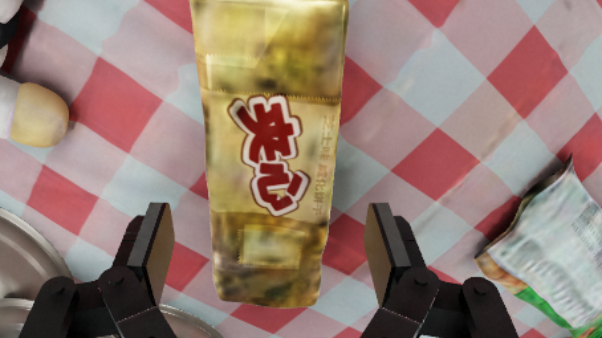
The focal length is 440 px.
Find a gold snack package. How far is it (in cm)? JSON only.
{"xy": [292, 28], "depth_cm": 15.4}
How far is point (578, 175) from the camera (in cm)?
24.1
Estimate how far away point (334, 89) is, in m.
0.166
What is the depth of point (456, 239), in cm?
26.3
